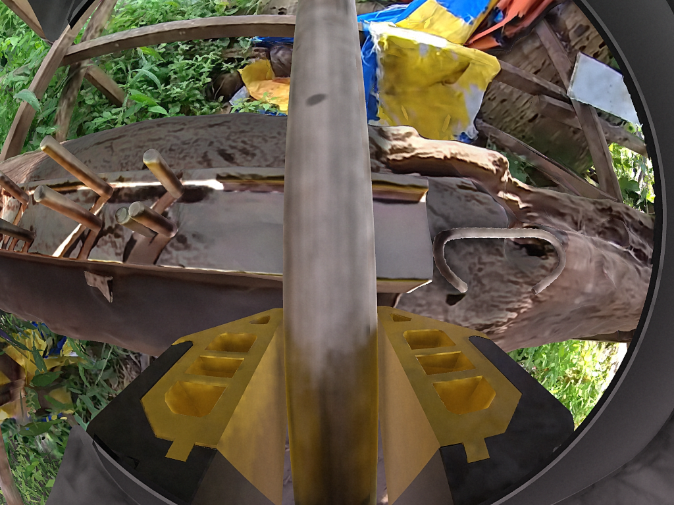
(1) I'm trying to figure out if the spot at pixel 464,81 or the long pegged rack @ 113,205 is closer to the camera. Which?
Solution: long pegged rack @ 113,205
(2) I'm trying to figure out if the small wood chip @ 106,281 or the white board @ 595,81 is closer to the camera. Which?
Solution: small wood chip
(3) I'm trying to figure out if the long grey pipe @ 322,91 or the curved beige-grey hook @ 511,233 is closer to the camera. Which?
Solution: long grey pipe
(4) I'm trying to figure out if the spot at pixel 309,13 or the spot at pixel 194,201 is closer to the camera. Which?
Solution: spot at pixel 309,13
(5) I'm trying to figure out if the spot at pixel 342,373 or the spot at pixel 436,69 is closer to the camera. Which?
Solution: spot at pixel 342,373
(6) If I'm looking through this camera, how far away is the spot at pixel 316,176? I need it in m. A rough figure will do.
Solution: 0.08
